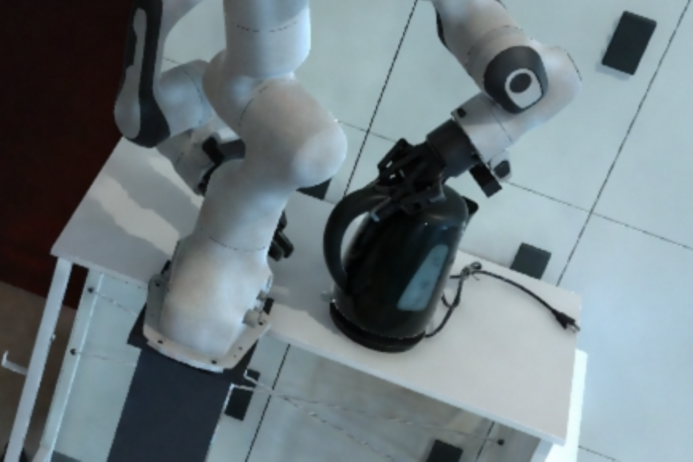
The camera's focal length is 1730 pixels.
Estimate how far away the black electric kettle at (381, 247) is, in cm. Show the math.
Actual span ≈ 19.9 cm
Edge pixels: (326, 224), (449, 275)
Span in the image = √((449 - 326)² + (275 - 224)²) = 133 px
Distance from the camera = focal length × actual span / span in the image = 1730 × 19.9 / 133 = 258.8 cm
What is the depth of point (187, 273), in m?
2.431
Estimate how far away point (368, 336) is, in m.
2.559
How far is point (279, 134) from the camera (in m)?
2.280
